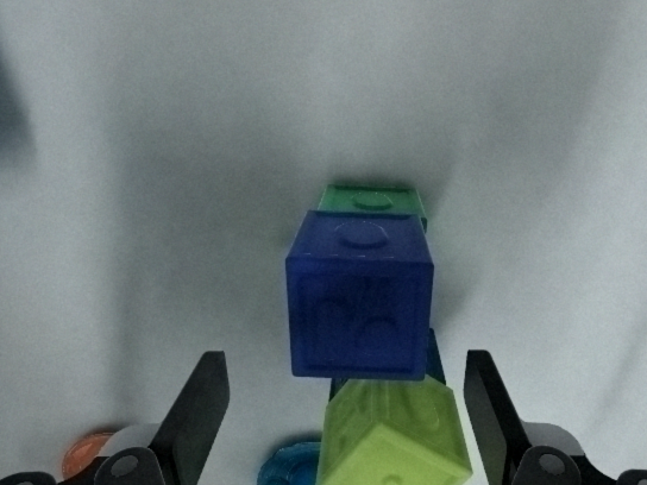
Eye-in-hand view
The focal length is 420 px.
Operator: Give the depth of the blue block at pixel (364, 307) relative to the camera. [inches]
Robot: Roughly 6.2 inches from the viewpoint.
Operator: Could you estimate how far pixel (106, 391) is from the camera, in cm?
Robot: Maybe 33.3 centimetres.
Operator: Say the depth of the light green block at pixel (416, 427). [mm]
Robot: 194 millimetres.
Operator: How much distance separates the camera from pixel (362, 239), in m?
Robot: Close to 0.165 metres.
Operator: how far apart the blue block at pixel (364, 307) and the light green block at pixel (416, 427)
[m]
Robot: That's roughly 0.077 metres.
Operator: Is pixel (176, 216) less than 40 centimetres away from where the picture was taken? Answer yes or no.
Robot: yes
